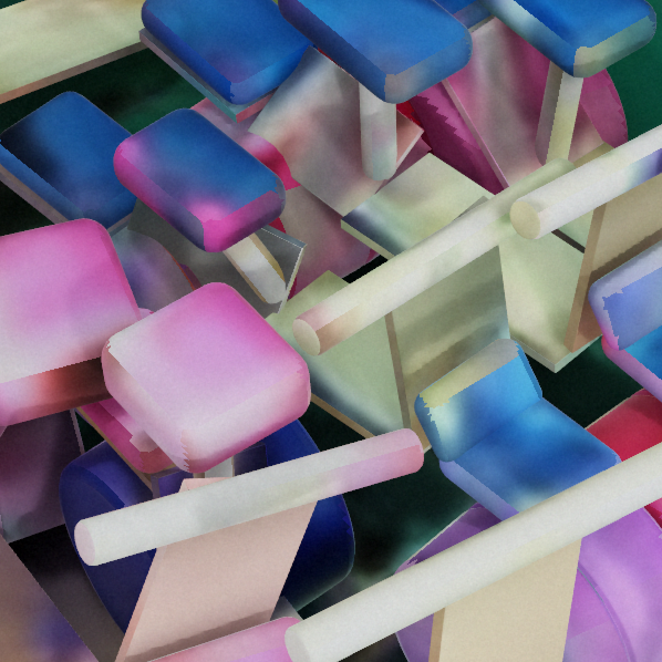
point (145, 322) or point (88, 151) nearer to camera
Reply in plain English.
Should be point (145, 322).
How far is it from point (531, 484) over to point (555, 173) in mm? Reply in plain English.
My estimate is 37 millimetres.
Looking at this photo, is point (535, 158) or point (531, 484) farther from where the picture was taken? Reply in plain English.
Point (535, 158) is further away.
